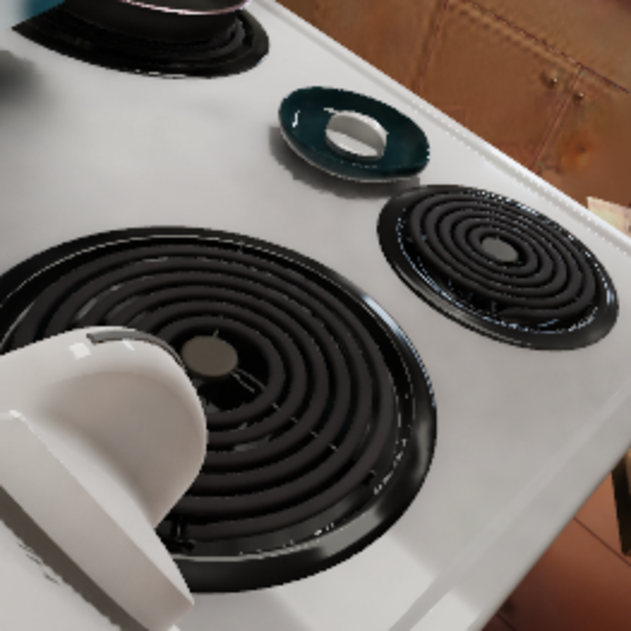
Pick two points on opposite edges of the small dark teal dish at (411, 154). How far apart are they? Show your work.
True size ≈ 12.4 cm
Opposite edges: (278, 114), (429, 157)
Size in the image = sqrt((429 - 278)^2 + (157 - 114)^2) = 157 px
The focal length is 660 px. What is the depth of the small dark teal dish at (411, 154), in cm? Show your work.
Depth = focal length * true size / size in the image = 660 * 12.4 / 157 = 52.1 cm
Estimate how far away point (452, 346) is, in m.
0.421
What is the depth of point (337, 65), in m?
0.659
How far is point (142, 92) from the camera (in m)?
0.521
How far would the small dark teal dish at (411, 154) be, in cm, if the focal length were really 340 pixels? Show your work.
Depth = focal length * true size / size in the image = 340 * 12.4 / 157 = 26.9 cm
